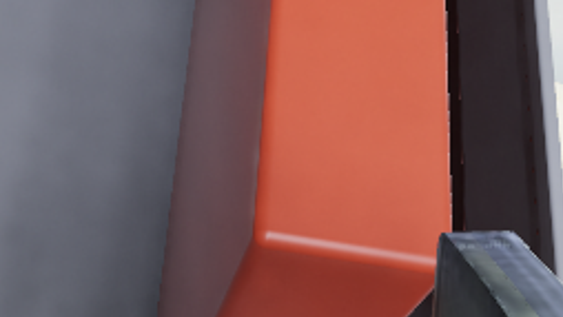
What's the camera depth reading for pixel <338, 289> (m)?
Answer:
0.211
What's the camera depth reading for pixel <262, 240> (m)?
Answer:
0.196
What's the camera depth reading for pixel <548, 123> (m)?
Answer:
0.250
